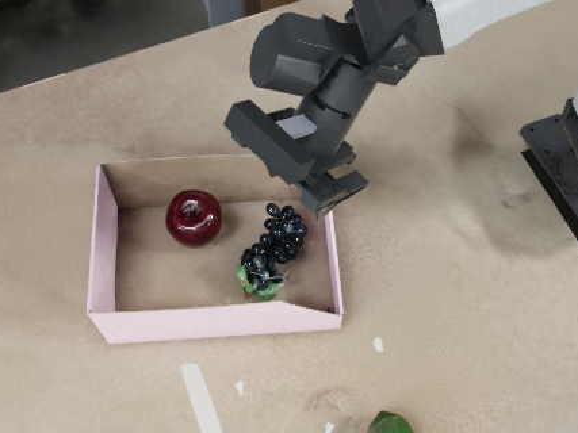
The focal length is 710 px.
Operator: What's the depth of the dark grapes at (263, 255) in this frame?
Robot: About 93.5 centimeters from the camera.
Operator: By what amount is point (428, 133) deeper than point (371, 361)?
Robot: Around 17.7 centimeters deeper.
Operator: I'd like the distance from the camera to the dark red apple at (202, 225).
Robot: Close to 92.4 centimeters.
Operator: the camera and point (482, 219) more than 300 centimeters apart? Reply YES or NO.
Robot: NO
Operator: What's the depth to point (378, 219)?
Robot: 102.1 centimeters, roughly.
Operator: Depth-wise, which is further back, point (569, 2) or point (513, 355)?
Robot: Point (569, 2), I'd say.
